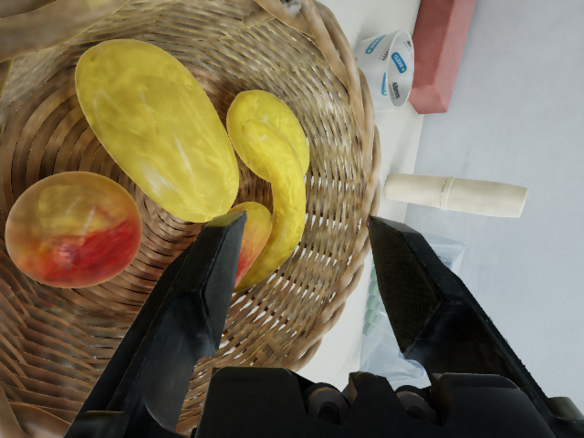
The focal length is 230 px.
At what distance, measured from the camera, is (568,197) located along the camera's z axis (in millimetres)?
406

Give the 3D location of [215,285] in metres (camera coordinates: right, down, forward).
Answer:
(-0.020, 0.017, 0.061)

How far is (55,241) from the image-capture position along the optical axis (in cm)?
9.0

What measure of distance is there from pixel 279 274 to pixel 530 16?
0.607 meters

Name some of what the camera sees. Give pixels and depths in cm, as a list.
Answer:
- red yellow fruit (72, 210): 8.8 cm
- cream cylinder (430, 193): 38.8 cm
- yellow banana (287, 234): 17.9 cm

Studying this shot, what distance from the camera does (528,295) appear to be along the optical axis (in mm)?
467

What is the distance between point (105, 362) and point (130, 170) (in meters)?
0.100

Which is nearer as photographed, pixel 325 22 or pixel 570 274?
pixel 325 22

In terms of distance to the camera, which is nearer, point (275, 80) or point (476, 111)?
point (275, 80)

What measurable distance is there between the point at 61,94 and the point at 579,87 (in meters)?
0.653

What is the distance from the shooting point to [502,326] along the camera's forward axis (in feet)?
1.664

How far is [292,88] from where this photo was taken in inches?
5.93

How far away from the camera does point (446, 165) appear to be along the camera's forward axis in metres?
0.520

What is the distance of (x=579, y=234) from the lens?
15.93 inches

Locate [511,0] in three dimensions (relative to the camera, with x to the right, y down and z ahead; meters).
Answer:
(0.387, -0.385, 0.406)

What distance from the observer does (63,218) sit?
87mm

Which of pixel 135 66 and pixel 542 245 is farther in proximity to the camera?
pixel 542 245

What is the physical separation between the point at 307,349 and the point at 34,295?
149 millimetres
